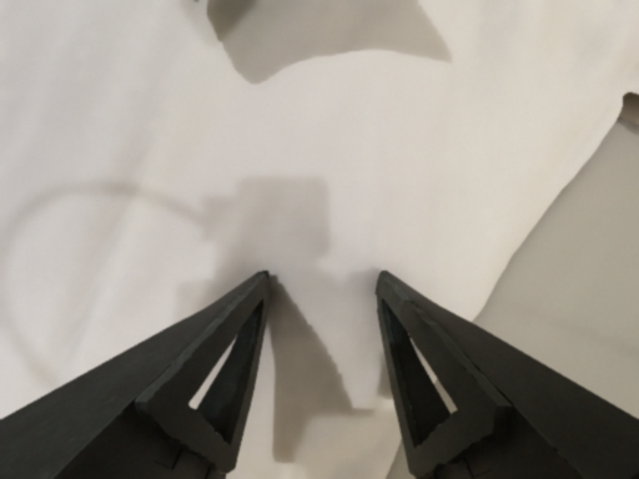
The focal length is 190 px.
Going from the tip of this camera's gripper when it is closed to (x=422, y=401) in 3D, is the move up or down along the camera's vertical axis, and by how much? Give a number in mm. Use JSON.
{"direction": "down", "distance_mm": 36}

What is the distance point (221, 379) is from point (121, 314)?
7.6cm

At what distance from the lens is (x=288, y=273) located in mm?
102

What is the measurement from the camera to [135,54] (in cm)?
9.7

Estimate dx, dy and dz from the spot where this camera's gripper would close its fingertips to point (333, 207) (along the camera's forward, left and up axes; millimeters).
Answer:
(2, -6, 38)

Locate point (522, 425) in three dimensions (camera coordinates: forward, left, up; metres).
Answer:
(0.030, -0.032, -0.030)

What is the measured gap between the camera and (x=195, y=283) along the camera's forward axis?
0.10 metres

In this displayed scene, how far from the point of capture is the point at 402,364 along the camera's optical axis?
74mm

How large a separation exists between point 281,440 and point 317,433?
0.81 inches

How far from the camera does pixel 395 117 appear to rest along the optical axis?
9.7 cm

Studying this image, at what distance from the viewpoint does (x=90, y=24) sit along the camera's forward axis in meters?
0.10

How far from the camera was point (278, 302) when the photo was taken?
102mm

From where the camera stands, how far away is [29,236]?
0.10 m

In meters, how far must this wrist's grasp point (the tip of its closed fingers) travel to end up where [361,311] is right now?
0.03

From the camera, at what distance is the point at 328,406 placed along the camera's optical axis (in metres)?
0.11

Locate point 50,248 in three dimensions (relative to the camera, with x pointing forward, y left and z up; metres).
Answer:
(0.102, 0.143, -0.005)

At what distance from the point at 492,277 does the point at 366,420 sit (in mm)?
106

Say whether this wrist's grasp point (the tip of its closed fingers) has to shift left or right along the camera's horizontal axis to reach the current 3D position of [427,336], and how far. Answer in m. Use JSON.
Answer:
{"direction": "right", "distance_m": 0.027}

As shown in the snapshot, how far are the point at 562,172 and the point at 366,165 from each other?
0.335ft

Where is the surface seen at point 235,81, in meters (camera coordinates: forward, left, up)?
(0.097, 0.043, 0.080)

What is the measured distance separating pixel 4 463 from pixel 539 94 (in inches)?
7.63

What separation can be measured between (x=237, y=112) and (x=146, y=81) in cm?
4.9
